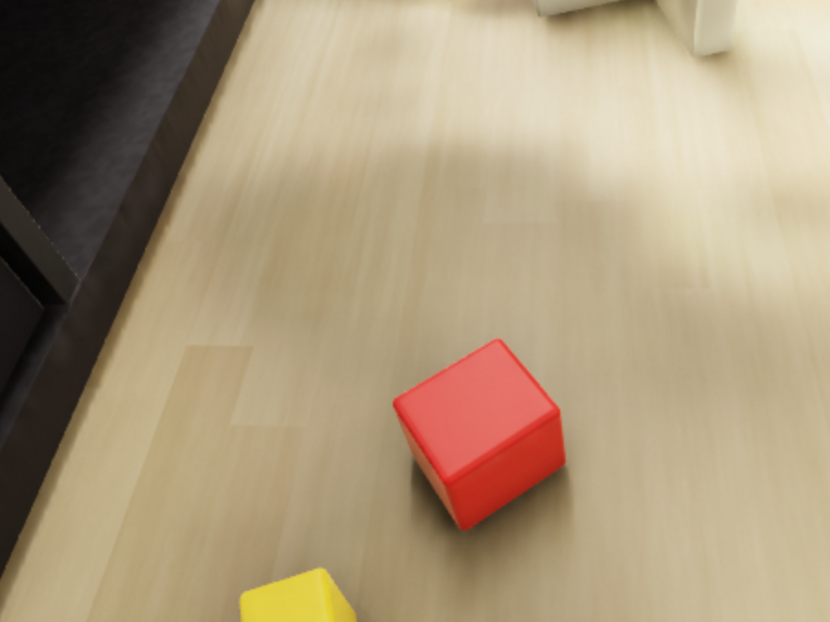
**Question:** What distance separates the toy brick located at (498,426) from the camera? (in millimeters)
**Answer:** 316 mm

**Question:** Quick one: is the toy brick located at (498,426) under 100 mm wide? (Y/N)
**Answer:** Y

